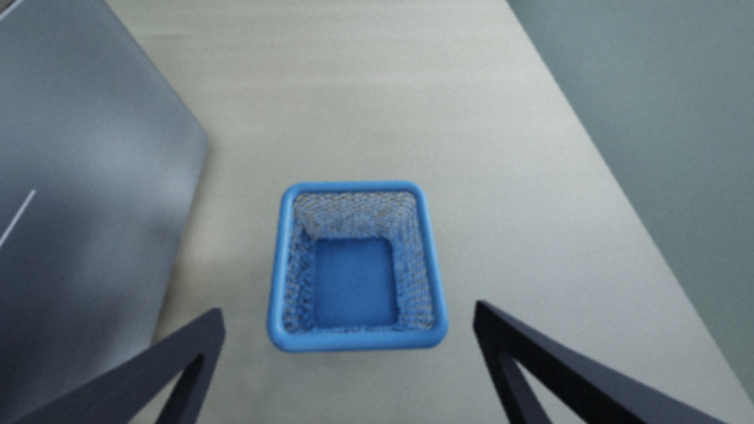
What width must the gripper clear to close on the blue mesh pen holder at (354, 315) in centimeters? Tell me briefly. Answer: Width-wise, the blue mesh pen holder at (354, 315) comes in at 7.7 centimeters.
